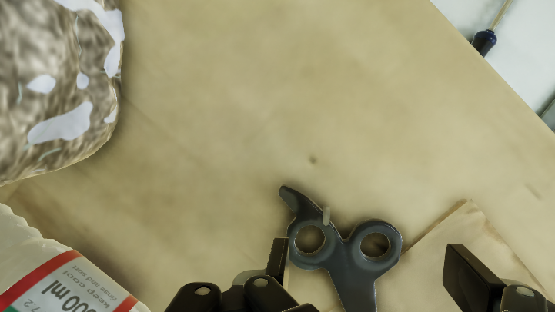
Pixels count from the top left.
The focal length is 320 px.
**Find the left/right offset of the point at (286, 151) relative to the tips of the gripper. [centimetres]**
3.9 cm left.

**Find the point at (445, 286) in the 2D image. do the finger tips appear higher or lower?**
Higher.

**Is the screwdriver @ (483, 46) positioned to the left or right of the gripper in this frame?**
Right.

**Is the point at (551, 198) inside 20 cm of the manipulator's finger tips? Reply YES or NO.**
YES.

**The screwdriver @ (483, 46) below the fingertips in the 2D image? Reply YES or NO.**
NO.

